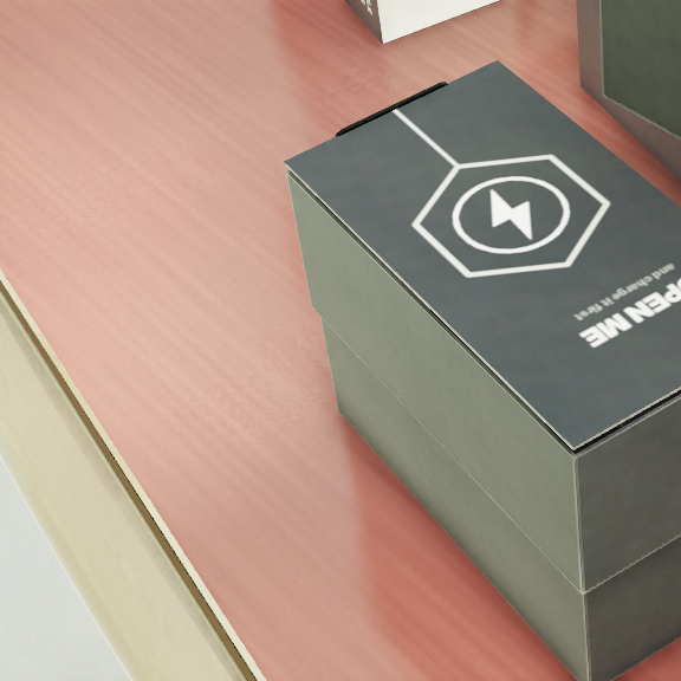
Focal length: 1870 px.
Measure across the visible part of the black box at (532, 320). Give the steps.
Physical size ≈ 11.8 cm
Endpoints: (422, 424), (666, 195)
Size in pixels = sqrt((666 - 422)^2 + (424 - 195)^2) = 335 px
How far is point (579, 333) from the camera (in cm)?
59.8
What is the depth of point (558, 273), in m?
0.62
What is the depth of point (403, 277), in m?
0.62
